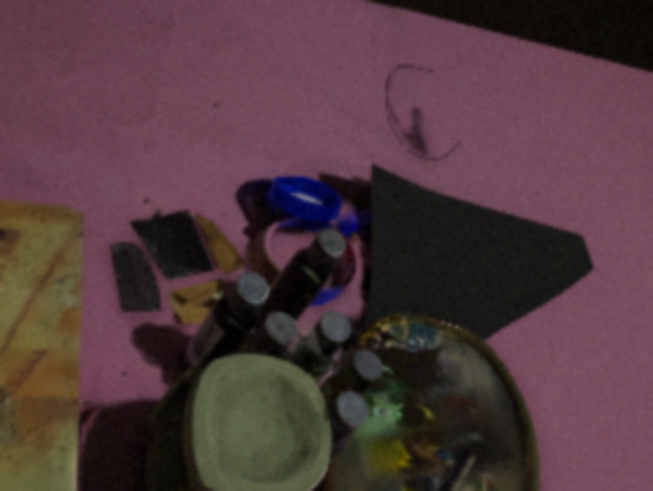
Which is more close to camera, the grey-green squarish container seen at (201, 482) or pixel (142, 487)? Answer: The grey-green squarish container seen at (201, 482).
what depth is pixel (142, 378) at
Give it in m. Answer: 0.519 m.
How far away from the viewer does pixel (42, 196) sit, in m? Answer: 0.570 m.
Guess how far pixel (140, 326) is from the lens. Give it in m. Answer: 0.541 m.
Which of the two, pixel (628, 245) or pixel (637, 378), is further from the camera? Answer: Pixel (628, 245).
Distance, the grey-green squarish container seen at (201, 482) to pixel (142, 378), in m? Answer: 0.131 m.
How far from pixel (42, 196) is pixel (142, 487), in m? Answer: 0.222 m.
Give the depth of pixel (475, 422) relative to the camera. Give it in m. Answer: 0.598 m.
